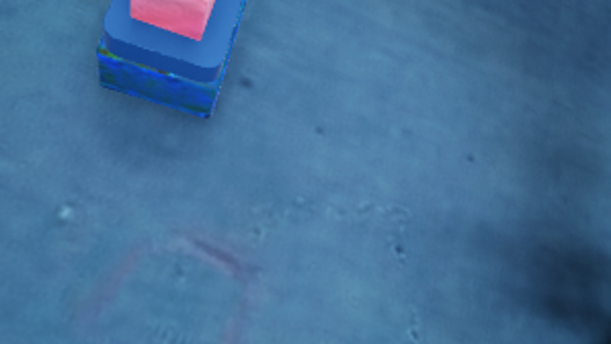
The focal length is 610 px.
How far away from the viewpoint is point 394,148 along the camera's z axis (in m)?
0.375

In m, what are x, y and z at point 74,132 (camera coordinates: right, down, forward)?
(-0.123, -0.022, 0.327)

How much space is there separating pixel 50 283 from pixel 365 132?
194 mm

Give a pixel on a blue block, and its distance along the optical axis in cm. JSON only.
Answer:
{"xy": [181, 76], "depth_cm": 31.4}

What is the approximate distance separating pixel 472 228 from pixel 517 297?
4.9cm

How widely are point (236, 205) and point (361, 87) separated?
4.49 inches

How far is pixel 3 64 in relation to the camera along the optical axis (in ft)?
1.078

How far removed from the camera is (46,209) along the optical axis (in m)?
0.310

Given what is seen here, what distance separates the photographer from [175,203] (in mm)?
328

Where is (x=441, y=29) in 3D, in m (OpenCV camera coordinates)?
(0.095, -0.100, 0.417)

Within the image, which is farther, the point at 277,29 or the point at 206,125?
the point at 277,29

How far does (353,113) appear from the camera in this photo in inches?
14.80

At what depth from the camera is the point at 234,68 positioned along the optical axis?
36.4 centimetres

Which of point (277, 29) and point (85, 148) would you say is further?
point (277, 29)

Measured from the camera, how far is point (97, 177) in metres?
0.322

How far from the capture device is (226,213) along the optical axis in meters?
0.334

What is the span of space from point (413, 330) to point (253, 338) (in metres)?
0.090

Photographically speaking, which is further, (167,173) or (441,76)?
(441,76)
